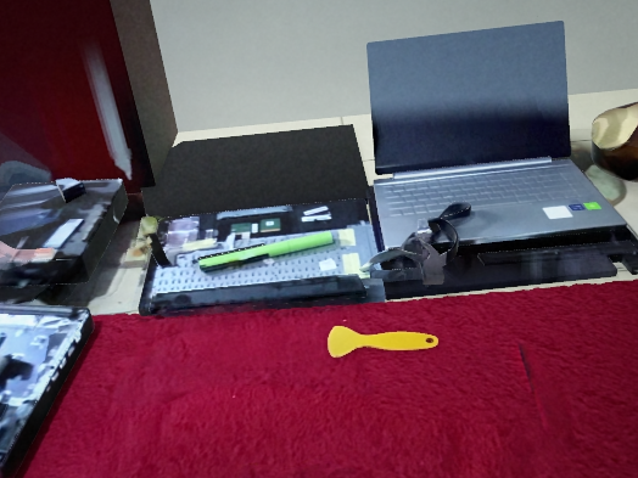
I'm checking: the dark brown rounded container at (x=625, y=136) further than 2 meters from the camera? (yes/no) No.
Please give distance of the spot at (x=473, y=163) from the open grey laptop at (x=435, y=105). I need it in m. 0.112
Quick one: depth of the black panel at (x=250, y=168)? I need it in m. 1.161
